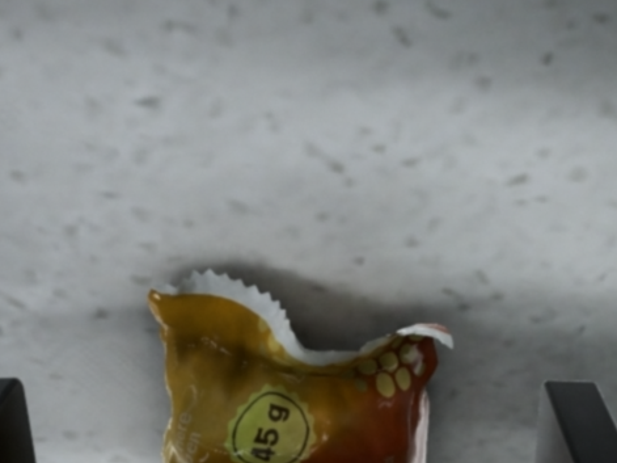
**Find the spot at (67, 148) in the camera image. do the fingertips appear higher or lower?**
In the camera image, the fingertips appear lower than the spot at (67, 148).

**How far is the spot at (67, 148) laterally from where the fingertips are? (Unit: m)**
Maybe 0.031m left.

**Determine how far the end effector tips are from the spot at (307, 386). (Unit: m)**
0.007m, roughly.

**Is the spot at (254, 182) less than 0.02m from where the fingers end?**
no

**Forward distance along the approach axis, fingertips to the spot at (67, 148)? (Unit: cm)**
Approx. 1.3cm.

